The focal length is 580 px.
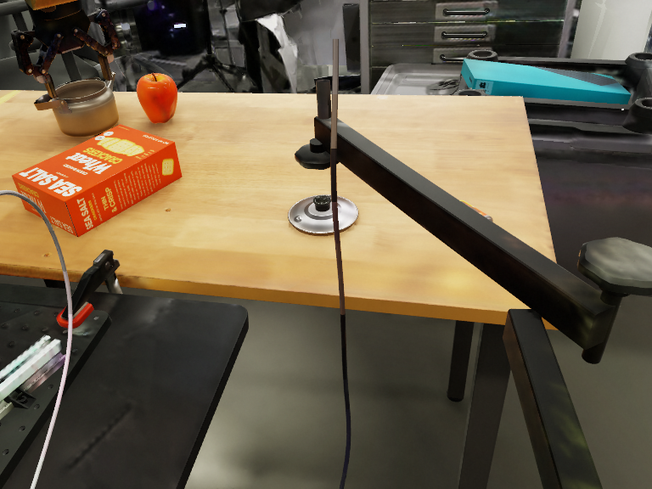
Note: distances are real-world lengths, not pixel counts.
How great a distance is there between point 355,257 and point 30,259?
426 millimetres

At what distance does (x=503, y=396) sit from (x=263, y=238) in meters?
0.370

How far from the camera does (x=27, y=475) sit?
19.22 inches

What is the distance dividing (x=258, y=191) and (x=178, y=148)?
22.2 cm

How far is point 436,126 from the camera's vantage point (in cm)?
100.3

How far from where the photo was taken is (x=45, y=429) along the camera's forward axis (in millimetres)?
526

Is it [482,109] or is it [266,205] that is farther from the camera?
[482,109]

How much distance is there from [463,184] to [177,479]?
561 millimetres

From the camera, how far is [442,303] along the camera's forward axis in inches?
25.29

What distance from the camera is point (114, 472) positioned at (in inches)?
19.23

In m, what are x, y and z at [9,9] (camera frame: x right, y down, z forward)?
(-1.265, -0.940, 2.252)

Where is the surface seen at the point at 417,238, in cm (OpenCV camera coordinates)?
(11.5, -0.8, 74.3)

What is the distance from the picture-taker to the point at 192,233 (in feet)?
2.548

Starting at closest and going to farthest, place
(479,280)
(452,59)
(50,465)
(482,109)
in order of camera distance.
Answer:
1. (50,465)
2. (479,280)
3. (482,109)
4. (452,59)

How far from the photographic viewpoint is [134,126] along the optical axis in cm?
107.9

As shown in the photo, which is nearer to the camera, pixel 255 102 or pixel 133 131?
pixel 133 131

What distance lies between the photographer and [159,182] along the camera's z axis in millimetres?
870
